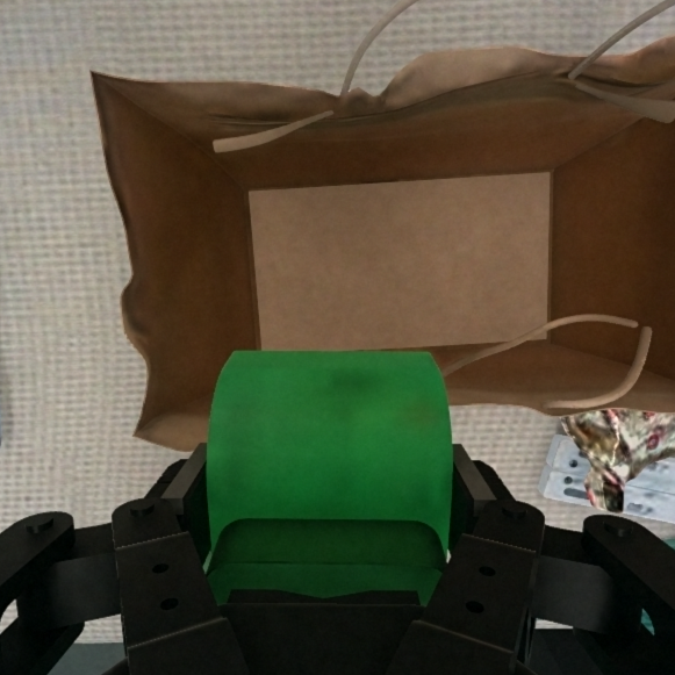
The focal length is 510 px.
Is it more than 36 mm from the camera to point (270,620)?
Yes
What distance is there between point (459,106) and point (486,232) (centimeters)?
I get 22 cm.
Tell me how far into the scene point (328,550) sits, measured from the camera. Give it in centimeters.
About 12 cm.
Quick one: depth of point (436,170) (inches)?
Around 17 in.
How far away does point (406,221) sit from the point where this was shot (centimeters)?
I'd say 46 cm.
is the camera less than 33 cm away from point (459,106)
Yes
